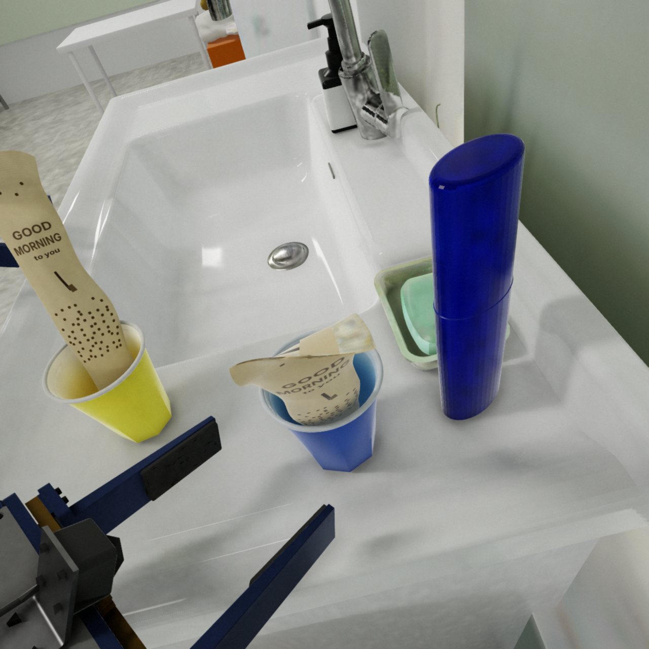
What's the front-to-back distance from the tap lever seen at 387,78 to the chrome sink drain stopper seen at 292,255, relative to the camera in meters?
around 0.197 metres

Quick one: depth of the chrome tap seen at 364,103 in meters?
around 0.573 metres

Distance of the yellow cup seen at 144,419 from the lens in meters?
around 0.348 metres

Distance from camera: which is greater, the toothbrush sachet seen at 25,206 or the dark blue container seen at 468,194?
the toothbrush sachet

How far off is the dark blue container seen at 468,194 from the chrome sink drain stopper seen at 292,255 in meters?
around 0.520 metres

How far is the tap lever seen at 387,78 away from the chrome tap seen at 364,103 in meters?
around 0.070 metres

What margin of depth does point 335,96 have over point 315,371 in meters?
around 0.433 metres

What is the distance between the camera and point 12,501 in meters?
around 0.229 metres

